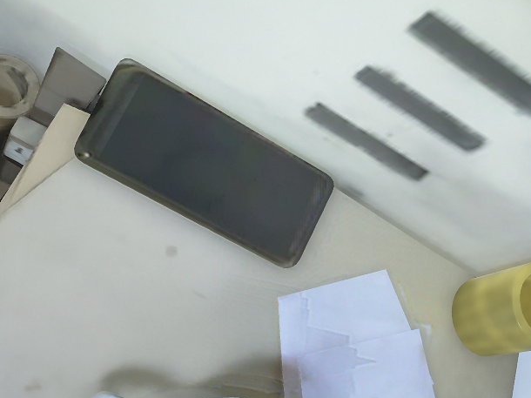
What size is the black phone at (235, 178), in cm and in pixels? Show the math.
Real size: about 17.6 cm
Endpoints: (95, 104), (317, 222)
Apparent size = sqrt((317 - 95)^2 + (222 - 104)^2) = 251 px
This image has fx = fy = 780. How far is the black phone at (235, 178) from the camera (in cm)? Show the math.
Depth = focal length * real size / apparent size = 780 * 17.6 / 251 = 54.7 cm
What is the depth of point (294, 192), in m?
0.571
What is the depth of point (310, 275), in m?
0.571
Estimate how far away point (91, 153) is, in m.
0.507
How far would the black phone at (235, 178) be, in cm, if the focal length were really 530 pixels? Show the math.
Depth = focal length * real size / apparent size = 530 * 17.6 / 251 = 37.2 cm
